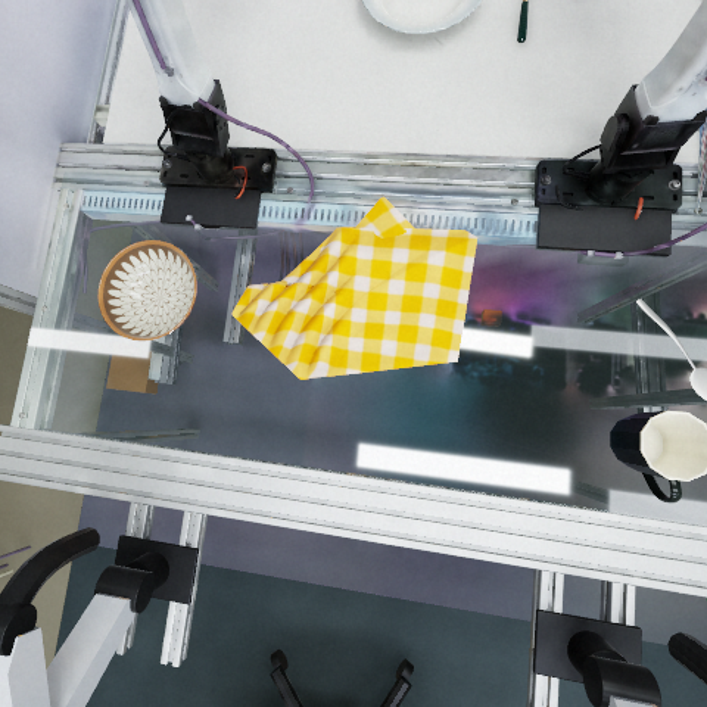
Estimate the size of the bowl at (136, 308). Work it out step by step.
True span ≈ 15.9 cm
Edges: (148, 240), (148, 340)
Span in pixels = 340 − 240 = 100 px
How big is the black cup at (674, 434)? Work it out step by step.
True span ≈ 9.1 cm
Edges: (639, 471), (693, 415)
Span in pixels = √((693 − 639)² + (471 − 415)²) = 78 px
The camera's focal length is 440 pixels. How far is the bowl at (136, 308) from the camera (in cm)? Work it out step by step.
Depth = focal length × true span ÷ span in pixels = 440 × 15.9 ÷ 100 = 70.0 cm
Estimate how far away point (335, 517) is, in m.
0.657
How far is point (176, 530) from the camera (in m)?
1.436
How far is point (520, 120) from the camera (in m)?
0.707
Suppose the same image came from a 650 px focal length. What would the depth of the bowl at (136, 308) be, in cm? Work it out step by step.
Depth = focal length × true span ÷ span in pixels = 650 × 15.9 ÷ 100 = 103.3 cm
